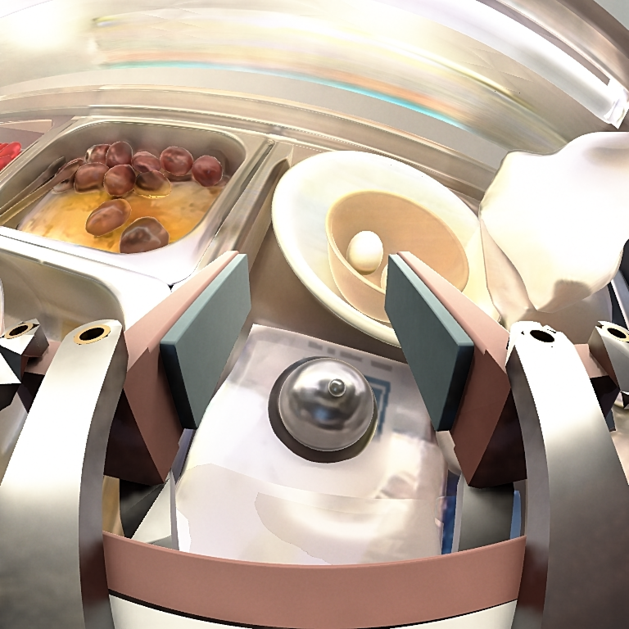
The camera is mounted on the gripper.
line length the white irregular form at column 574, row 245 to the surface at column 160, row 254 ... 31.8 centimeters
the surface at column 555, row 238 depth value ... 19.9 centimeters
farther target (the egg at column 364, row 251, the silver service bell at column 302, row 417) ... The egg
closer one (the surface at column 46, row 309, the white irregular form at column 574, row 245) ... The white irregular form at column 574, row 245
